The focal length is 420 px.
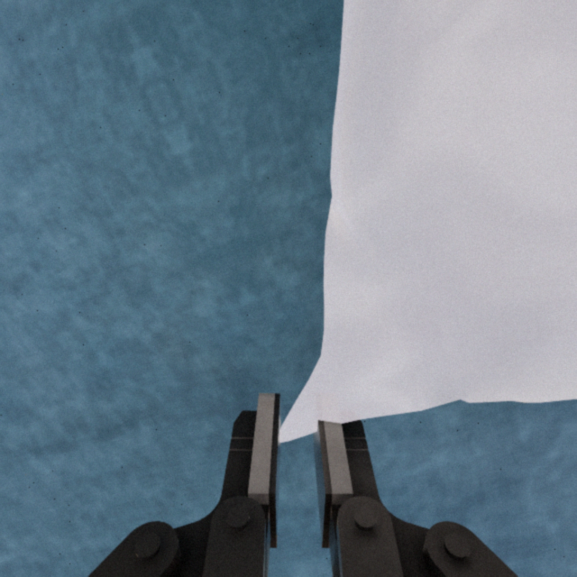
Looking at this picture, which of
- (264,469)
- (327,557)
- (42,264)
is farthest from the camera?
(327,557)

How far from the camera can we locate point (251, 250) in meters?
0.174

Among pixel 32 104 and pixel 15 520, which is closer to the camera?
pixel 32 104

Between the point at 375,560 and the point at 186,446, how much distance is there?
0.147 m

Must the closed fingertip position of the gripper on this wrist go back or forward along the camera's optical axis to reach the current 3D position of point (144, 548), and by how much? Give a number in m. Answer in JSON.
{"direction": "back", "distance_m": 0.045}

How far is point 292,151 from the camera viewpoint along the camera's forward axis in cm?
16.0

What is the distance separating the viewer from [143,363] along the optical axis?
196 mm

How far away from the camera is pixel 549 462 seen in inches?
7.98

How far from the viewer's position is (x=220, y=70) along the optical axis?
0.152 meters

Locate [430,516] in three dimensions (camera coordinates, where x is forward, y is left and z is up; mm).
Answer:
(218, -75, -120)

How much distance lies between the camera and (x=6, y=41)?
15.2cm

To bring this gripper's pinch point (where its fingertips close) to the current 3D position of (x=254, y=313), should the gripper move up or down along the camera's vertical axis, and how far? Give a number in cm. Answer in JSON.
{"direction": "up", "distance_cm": 3.4}

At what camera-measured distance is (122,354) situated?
195mm

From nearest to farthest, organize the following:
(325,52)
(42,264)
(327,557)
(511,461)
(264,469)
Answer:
(264,469), (325,52), (42,264), (511,461), (327,557)

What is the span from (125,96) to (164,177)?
32 millimetres

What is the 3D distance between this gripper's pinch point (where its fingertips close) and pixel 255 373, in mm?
67

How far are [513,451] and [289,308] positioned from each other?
131mm

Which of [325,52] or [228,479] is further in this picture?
[325,52]

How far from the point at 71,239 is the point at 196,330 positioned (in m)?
0.066

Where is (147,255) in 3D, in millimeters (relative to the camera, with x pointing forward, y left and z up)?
(177, 60, 14)

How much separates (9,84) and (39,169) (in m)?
0.031

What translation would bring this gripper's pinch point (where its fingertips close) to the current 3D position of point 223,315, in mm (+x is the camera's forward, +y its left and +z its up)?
(55, 32, 33)

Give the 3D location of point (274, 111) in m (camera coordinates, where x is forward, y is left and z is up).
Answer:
(0.155, 0.005, 0.066)

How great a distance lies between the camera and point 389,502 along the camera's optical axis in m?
0.217

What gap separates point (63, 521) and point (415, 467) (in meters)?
0.196

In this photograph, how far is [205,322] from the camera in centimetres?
18.7
